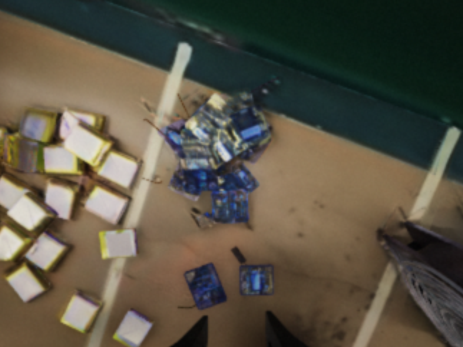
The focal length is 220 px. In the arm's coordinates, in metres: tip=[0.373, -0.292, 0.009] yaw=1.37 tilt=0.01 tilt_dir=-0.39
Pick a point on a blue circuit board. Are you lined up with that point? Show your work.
Blue circuit board: at (263, 276)
Going straight down, the gripper lands at: (238, 261)
Gap right in the image ≈ 0.022 m
Gap up in the image ≈ -0.015 m
Image right, in the arm's axes = (cos(yaw), sin(yaw)) = (cos(1.37), sin(1.37)) = (0.199, 0.980)
Image up, in the arm's axes = (-sin(yaw), cos(yaw)) = (-0.980, 0.199)
Move = gap right × image right + gap up × image up = 0.022 × (0.199, 0.980) + (-0.015) × (-0.980, 0.199) = (0.019, 0.019) m
Goal = tip + move = (0.373, -0.292) + (0.019, 0.019) = (0.392, -0.273) m
Distance to move = √(0.019² + 0.019²) = 0.027 m
Lined up (within 0.02 m)? 0.027 ≥ 0.02, so no
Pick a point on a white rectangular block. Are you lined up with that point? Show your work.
White rectangular block: at (88, 311)
Going straight down, the gripper lands at: (238, 261)
Gap right in the image ≈ -0.141 m
Gap up in the image ≈ -0.047 m
Image right, in the arm's axes = (cos(yaw), sin(yaw)) = (cos(1.37), sin(1.37)) = (0.199, 0.980)
Image up, in the arm's axes = (-sin(yaw), cos(yaw)) = (-0.980, 0.199)
Move = gap right × image right + gap up × image up = -0.141 × (0.199, 0.980) + (-0.047) × (-0.980, 0.199) = (0.018, -0.148) m
Goal = tip + move = (0.373, -0.292) + (0.018, -0.148) = (0.391, -0.440) m
Distance to move = √(0.018² + (-0.148)²) = 0.149 m
Lined up (within 0.02 m)? 0.149 ≥ 0.02, so no
